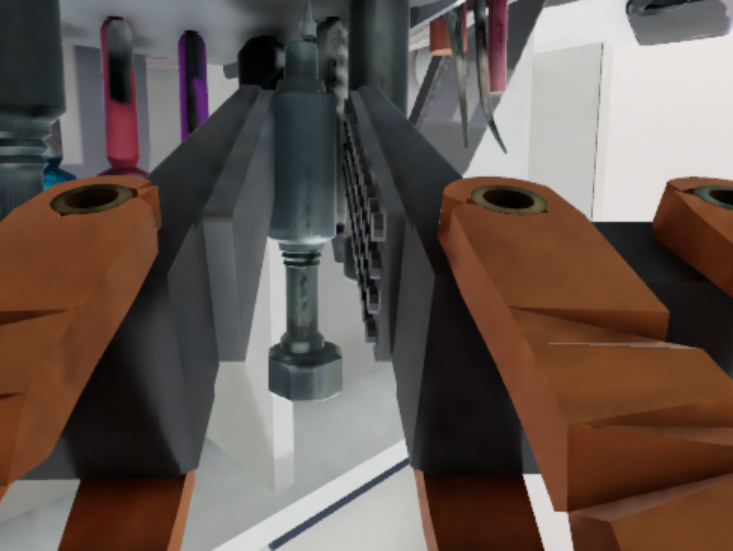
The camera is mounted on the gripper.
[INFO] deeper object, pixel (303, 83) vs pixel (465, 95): pixel (465, 95)
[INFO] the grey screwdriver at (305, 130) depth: 9.7cm
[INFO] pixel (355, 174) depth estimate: 7.9cm
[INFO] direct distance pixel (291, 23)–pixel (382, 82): 4.3cm
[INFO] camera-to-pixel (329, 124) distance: 10.0cm
